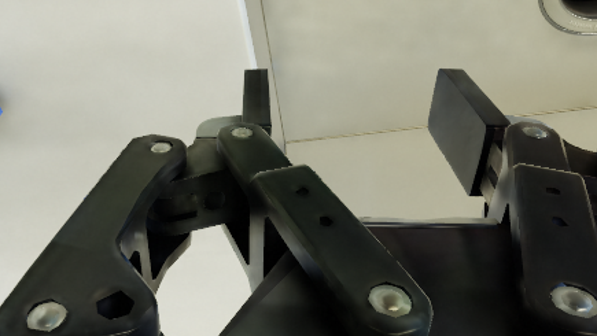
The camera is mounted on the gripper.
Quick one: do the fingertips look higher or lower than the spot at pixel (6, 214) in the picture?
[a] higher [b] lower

[a]

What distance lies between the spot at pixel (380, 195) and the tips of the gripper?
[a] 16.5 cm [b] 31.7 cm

[b]

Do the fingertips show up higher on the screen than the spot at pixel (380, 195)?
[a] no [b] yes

[b]

